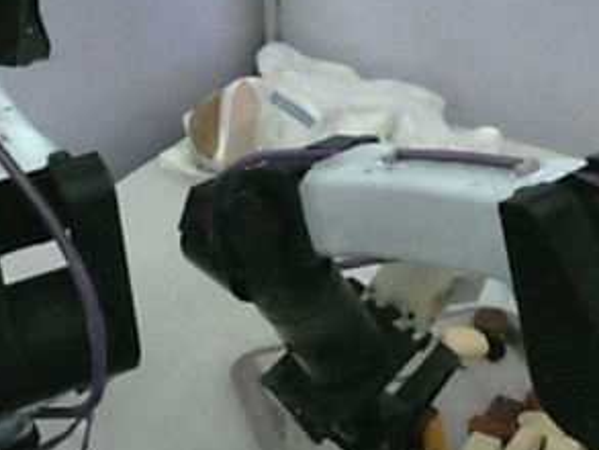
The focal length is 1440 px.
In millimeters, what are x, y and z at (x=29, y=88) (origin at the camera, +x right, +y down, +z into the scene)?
(-255, -128, 1380)

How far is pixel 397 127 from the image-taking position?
4.888ft

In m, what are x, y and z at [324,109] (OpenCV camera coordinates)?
(0.025, -0.118, 1.481)

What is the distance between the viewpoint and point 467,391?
3.826 feet

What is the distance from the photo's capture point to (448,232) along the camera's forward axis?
74.3 cm

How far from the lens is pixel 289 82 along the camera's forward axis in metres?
1.536

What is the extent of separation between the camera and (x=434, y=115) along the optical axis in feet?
5.020

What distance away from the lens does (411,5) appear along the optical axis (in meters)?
1.580

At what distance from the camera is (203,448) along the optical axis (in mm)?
1118

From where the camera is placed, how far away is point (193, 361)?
1.215m

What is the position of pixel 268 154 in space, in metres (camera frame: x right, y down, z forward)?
(-0.017, -0.040, 0.829)

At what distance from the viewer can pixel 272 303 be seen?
889 mm
